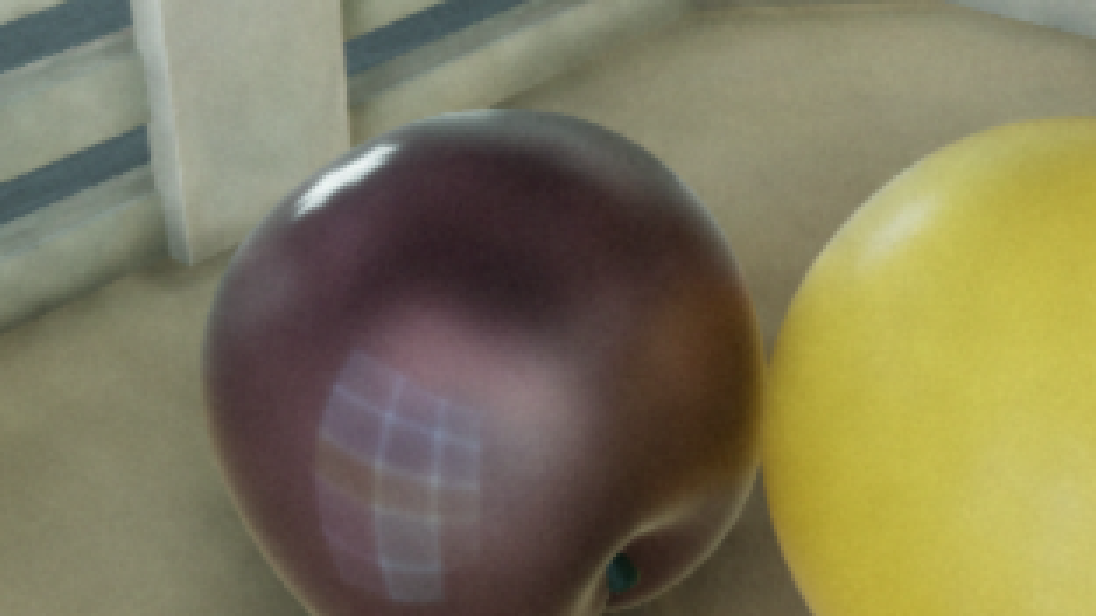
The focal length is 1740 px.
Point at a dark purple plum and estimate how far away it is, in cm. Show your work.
Pixel: (446, 390)
Edges: (250, 535), (722, 231)
Size in pixels = sqrt((722 - 250)**2 + (535 - 231)**2) = 561 px
Physical size ~ 4.9 cm
Distance from the camera = focal length * physical size / size in pixels = 1740 * 4.9 / 561 = 15.2 cm
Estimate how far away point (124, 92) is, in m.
0.225
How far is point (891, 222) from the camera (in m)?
0.134
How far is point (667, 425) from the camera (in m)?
0.142
